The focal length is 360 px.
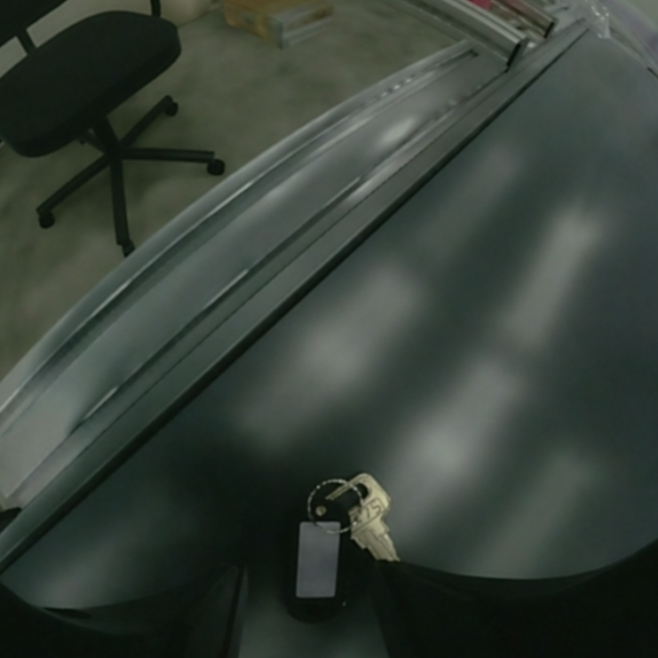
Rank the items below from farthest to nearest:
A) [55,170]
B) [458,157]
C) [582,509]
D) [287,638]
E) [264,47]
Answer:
[264,47], [55,170], [458,157], [582,509], [287,638]

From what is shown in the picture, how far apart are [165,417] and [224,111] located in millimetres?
1292

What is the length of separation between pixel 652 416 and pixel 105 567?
0.269m

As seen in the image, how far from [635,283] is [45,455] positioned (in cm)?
30.7

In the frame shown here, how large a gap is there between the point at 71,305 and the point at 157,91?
907 mm

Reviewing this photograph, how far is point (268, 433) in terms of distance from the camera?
119 millimetres

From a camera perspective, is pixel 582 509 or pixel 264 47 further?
pixel 264 47

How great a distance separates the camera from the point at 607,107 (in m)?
0.219

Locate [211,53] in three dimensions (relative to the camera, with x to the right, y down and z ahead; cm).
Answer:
(-46.7, -118.5, 117.8)

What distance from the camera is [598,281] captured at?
158 millimetres

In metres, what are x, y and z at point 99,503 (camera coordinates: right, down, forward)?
(-0.081, 0.065, 0.102)

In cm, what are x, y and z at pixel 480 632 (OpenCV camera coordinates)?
(2.9, 5.3, 4.5)

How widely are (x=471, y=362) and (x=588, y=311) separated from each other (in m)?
0.079

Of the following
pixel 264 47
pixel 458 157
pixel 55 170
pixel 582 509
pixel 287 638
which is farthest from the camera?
pixel 264 47

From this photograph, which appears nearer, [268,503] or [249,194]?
[268,503]

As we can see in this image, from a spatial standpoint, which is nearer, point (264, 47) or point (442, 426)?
point (442, 426)

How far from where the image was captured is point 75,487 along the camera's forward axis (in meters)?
0.102

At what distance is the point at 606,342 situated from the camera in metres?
0.149

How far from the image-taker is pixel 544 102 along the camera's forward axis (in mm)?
196

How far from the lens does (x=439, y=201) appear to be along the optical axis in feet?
0.503

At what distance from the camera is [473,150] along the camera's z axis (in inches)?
6.55

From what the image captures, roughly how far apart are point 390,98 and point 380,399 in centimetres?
16.7

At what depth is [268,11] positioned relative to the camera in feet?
3.604
